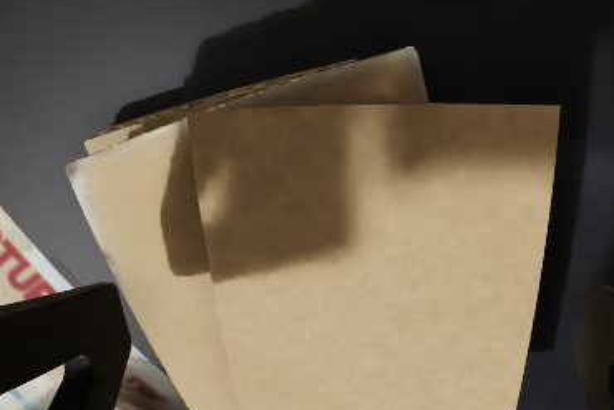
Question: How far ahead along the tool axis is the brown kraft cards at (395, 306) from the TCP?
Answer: 1 centimeter

